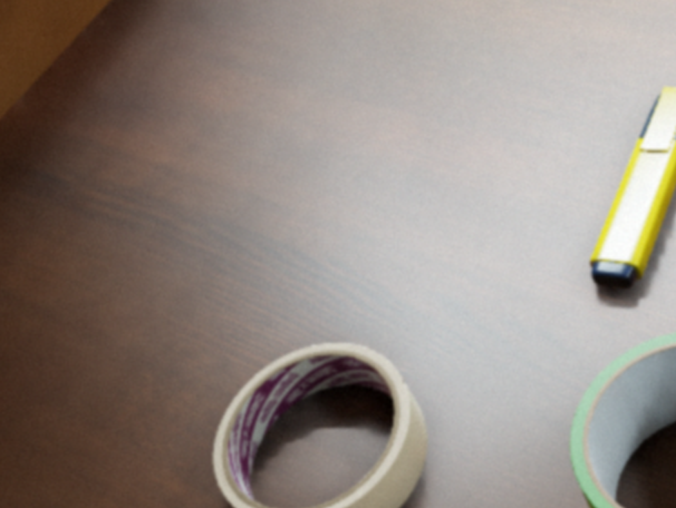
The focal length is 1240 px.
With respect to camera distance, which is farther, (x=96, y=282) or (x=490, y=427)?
(x=96, y=282)

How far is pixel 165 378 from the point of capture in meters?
0.620

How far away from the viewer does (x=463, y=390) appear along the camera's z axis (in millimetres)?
548

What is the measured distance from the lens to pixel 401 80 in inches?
27.58

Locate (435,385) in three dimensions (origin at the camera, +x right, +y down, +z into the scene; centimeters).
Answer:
(4.4, 5.9, 55.6)

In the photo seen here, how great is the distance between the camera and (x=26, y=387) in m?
0.653

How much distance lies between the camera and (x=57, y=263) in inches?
27.83

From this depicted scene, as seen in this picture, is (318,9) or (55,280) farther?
(318,9)

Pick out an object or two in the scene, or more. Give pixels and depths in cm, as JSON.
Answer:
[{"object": "cream tape roll", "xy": [376, 371], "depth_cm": 54.3}, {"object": "yellow highlighter", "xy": [647, 202], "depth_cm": 55.9}]

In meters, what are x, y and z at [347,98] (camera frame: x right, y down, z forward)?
(0.005, -0.088, 0.708)

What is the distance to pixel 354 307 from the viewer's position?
60.4 cm

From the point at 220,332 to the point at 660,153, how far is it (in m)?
0.233

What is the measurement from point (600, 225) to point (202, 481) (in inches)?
8.60

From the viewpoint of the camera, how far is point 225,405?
0.594 meters

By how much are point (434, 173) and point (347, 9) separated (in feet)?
0.546

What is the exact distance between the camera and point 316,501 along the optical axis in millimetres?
540

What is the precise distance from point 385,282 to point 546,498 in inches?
5.93

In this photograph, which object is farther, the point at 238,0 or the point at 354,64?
the point at 238,0
